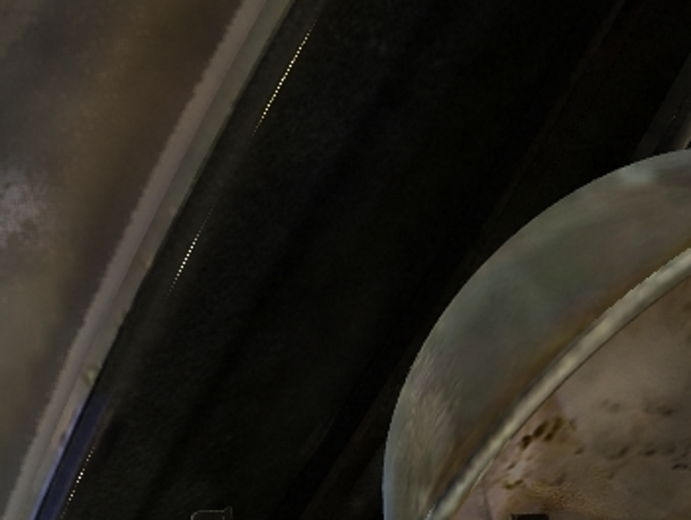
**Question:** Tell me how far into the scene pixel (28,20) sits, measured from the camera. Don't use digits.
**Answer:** nineteen centimetres

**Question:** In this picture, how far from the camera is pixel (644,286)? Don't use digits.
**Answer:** nine centimetres

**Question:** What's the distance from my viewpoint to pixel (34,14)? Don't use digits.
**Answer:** nineteen centimetres

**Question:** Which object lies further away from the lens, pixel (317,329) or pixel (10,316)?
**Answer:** pixel (317,329)

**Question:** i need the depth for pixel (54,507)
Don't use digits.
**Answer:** thirty-one centimetres

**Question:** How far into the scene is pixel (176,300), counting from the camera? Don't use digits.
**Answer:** twenty-eight centimetres

